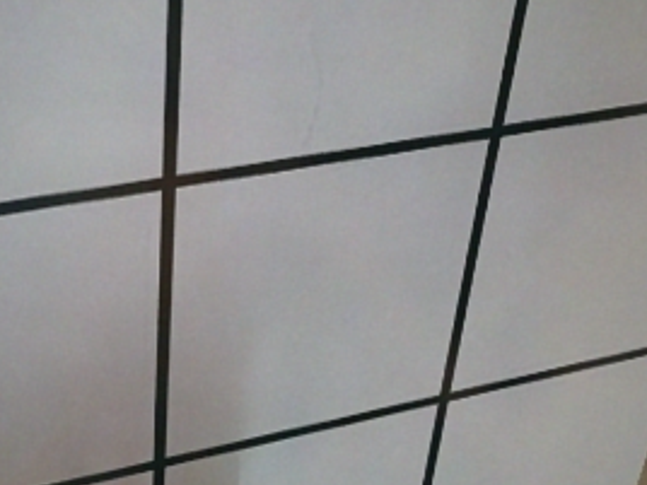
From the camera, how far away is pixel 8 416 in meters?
0.360

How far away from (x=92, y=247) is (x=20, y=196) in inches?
1.05

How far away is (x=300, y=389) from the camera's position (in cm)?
40.5

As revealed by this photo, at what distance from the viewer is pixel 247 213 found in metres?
0.358

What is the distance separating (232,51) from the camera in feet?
1.079

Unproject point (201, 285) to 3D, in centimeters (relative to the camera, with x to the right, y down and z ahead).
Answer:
(-3.4, 1.2, 36.5)

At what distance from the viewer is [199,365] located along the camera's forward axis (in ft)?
1.249

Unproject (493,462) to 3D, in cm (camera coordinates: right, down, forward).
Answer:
(6.0, 7.8, 46.7)

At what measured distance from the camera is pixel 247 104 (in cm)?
33.9

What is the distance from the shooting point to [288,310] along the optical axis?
384 millimetres

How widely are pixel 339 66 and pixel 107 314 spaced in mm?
92

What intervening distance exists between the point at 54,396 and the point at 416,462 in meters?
0.141

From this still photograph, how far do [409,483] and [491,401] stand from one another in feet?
0.132

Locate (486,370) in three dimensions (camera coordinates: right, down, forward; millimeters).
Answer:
(54, 43, 438)

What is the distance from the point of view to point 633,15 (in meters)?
0.381

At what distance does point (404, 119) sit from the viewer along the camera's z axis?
1.197ft
